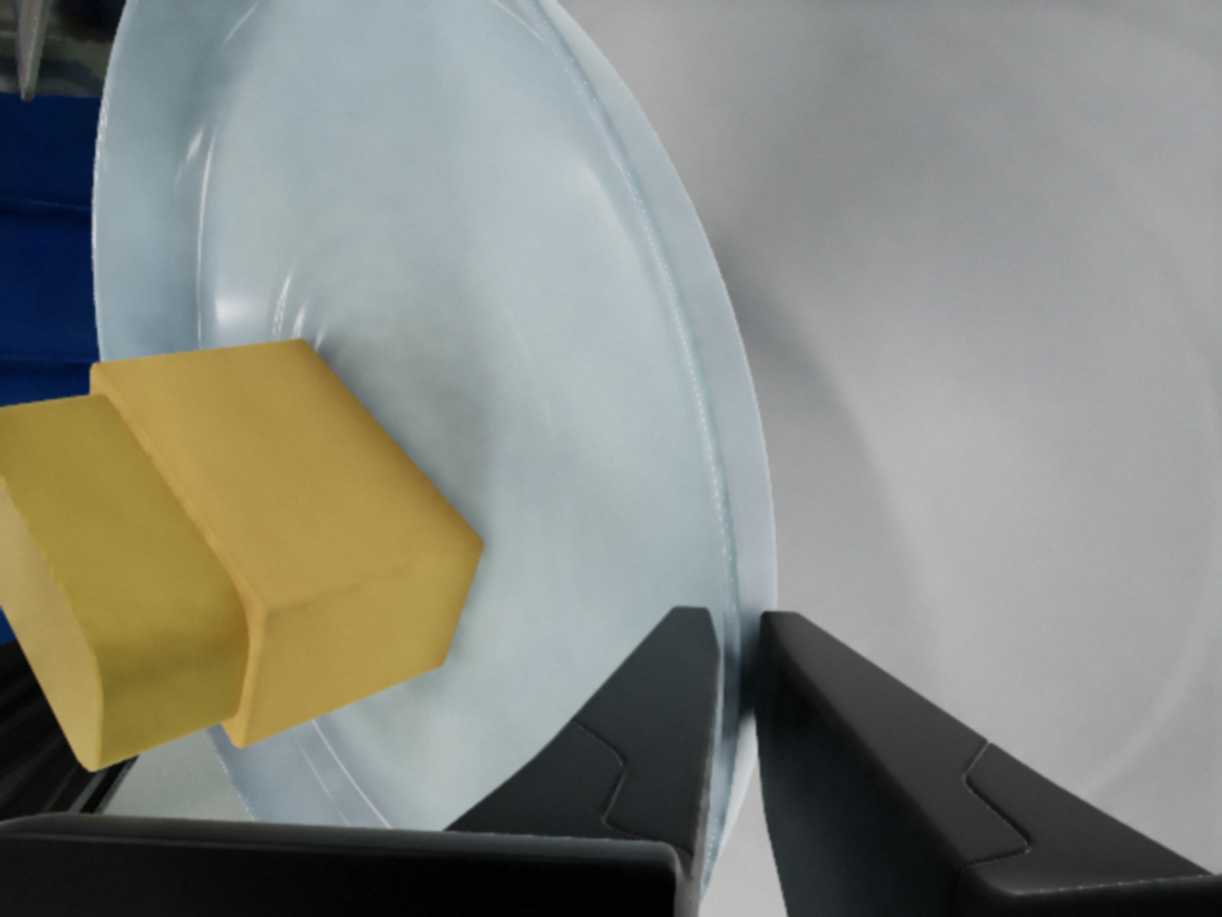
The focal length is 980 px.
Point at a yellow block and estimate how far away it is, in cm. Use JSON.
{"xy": [218, 583], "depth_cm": 13.6}
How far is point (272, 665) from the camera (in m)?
0.141
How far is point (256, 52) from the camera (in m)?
0.178
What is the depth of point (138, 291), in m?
0.217
